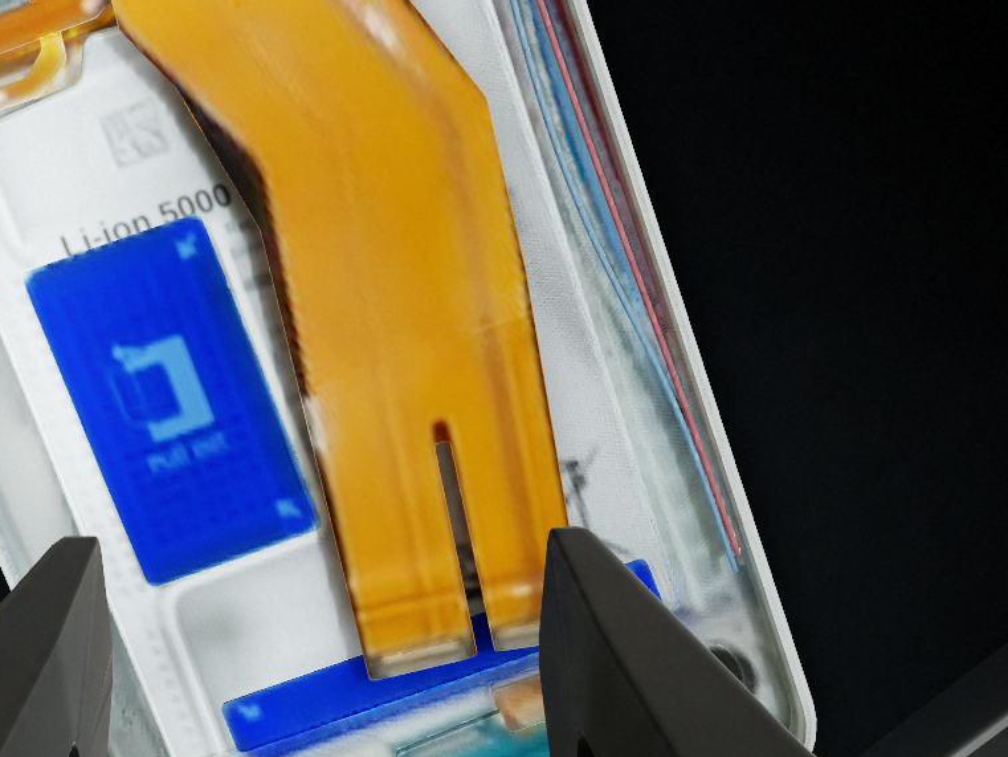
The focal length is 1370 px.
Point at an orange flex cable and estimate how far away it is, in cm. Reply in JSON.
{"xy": [315, 104], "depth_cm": 13.6}
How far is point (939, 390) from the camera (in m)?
0.155
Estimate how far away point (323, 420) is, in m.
0.142
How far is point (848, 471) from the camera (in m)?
0.156
